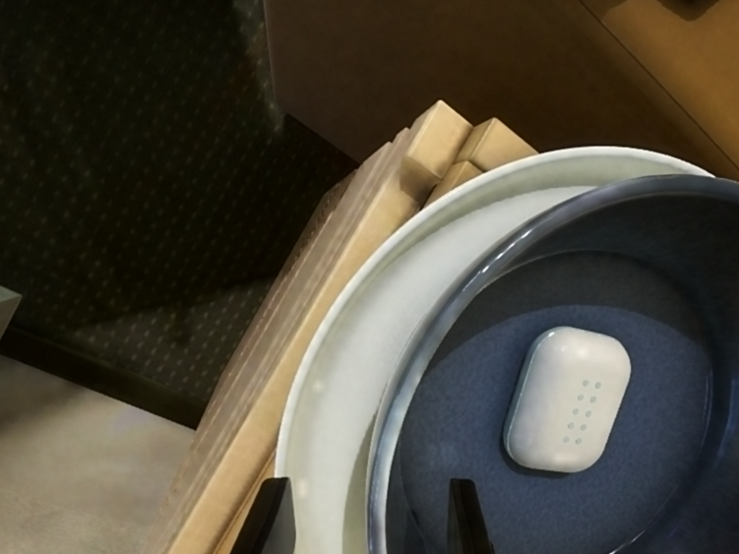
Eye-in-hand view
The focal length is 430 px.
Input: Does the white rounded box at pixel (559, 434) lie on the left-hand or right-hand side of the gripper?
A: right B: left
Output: A
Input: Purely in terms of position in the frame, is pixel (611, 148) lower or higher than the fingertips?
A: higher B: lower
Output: A
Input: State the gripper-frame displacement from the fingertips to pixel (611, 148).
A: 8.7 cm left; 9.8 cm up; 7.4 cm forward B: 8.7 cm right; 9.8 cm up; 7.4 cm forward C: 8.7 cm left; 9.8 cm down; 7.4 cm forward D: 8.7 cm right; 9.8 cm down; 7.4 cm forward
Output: B
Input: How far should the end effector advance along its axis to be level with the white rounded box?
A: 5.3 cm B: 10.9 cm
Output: A
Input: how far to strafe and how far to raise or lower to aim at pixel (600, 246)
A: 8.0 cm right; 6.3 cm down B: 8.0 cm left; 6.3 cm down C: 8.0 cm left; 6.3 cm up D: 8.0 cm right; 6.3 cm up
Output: D
